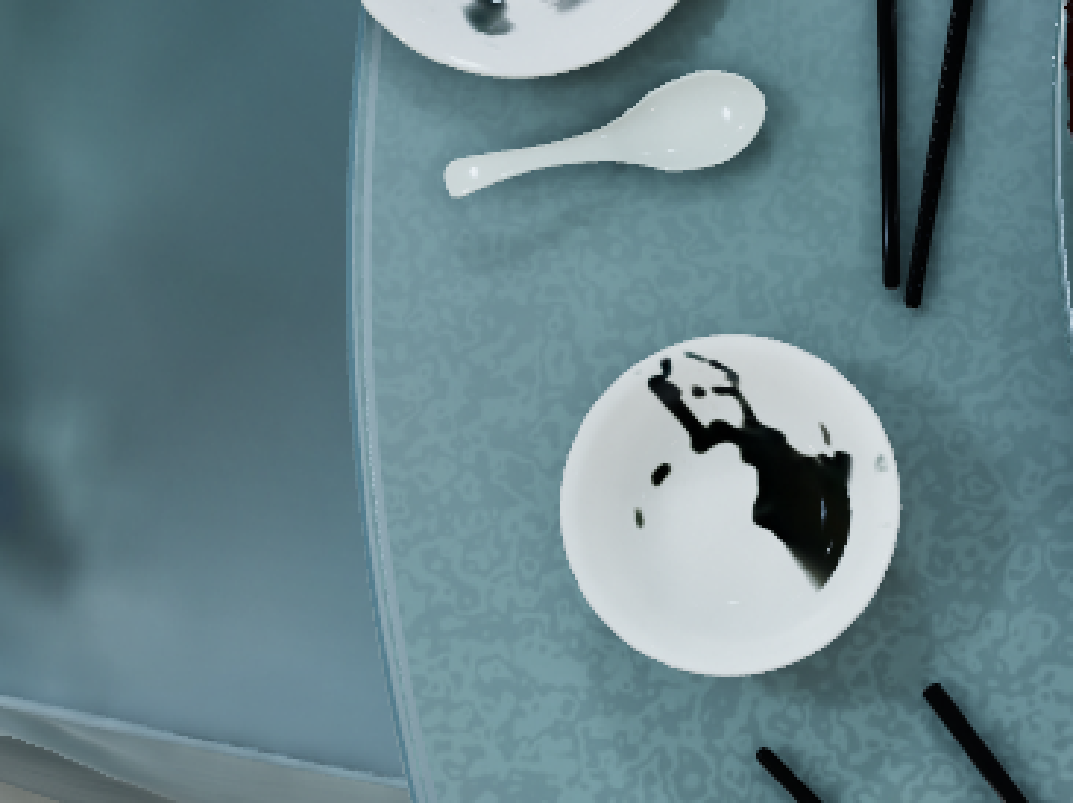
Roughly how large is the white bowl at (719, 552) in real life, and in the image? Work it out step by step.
Real span ≈ 11.7 cm
Opposite edges: (729, 334), (729, 676)
Span in pixels = 676 - 334 = 342 px
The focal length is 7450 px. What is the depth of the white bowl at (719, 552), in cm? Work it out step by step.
Depth = focal length * real span / span in pixels = 7450 * 11.7 / 342 = 254.9 cm
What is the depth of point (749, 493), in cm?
258.3
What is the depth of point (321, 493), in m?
2.932
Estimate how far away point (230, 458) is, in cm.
294.0
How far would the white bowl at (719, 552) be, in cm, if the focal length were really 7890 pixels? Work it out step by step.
Depth = focal length * real span / span in pixels = 7890 * 11.7 / 342 = 269.9 cm
